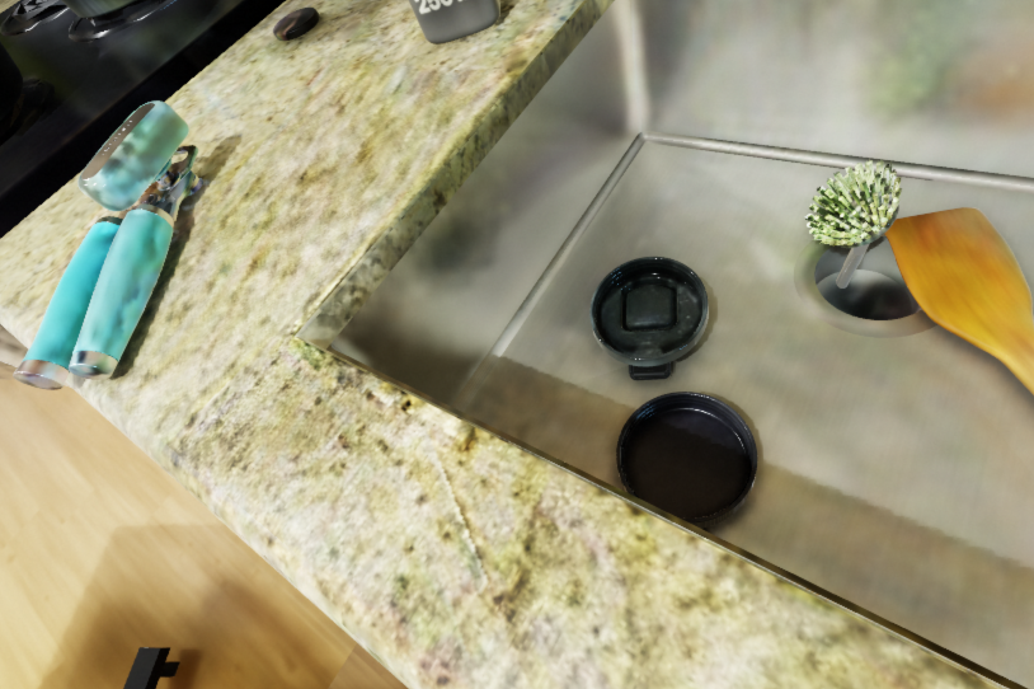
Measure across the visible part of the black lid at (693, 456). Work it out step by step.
True size ≈ 9.4 cm
Edge pixels: (626, 422), (753, 486)
Size in pixels = √((753 - 626)² + (486 - 422)²) = 142 px
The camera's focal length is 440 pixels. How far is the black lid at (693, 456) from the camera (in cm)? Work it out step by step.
Distance = focal length × true size / size in pixels = 440 × 9.4 / 142 = 29.1 cm
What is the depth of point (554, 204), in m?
0.397
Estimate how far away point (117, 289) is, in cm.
26.3
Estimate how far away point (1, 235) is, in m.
0.398
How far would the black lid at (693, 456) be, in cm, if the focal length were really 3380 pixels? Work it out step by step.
Distance = focal length × true size / size in pixels = 3380 × 9.4 / 142 = 223.7 cm
